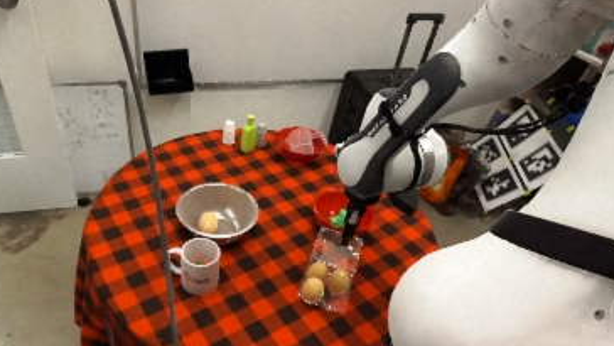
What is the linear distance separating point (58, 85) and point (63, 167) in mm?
375

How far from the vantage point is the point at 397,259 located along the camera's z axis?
42.07 inches

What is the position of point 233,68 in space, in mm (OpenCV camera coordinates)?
(-378, -502, 2065)

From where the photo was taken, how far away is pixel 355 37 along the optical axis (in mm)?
2237

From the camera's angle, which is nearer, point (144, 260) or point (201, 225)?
point (144, 260)

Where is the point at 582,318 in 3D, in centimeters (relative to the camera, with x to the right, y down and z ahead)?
(16.2, 8.9, 27.0)

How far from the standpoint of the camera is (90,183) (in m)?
2.028

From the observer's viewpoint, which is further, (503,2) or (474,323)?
(503,2)

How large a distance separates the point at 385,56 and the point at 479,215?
1051 mm

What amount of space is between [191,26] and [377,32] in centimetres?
94.5

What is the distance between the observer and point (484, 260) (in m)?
0.300

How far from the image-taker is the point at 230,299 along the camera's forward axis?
0.863m

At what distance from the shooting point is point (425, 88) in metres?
0.561

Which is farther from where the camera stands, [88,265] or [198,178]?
[198,178]

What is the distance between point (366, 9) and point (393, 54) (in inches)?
12.72

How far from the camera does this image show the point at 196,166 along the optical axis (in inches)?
48.22

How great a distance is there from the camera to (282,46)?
210.3cm
